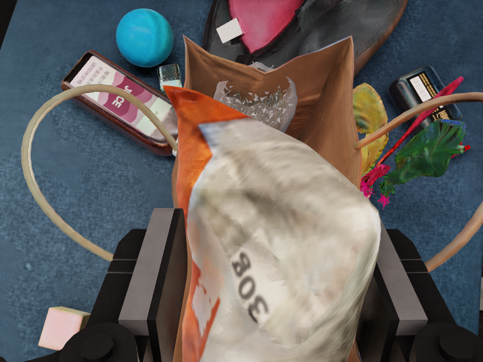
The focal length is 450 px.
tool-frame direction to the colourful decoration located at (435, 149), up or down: down
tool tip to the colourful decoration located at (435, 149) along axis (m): 0.219
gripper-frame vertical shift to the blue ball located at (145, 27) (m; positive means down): 0.038
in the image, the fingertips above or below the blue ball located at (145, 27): below
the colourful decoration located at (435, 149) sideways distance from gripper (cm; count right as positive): 14.2
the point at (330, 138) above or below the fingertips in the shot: above
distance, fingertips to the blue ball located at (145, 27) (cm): 42.1
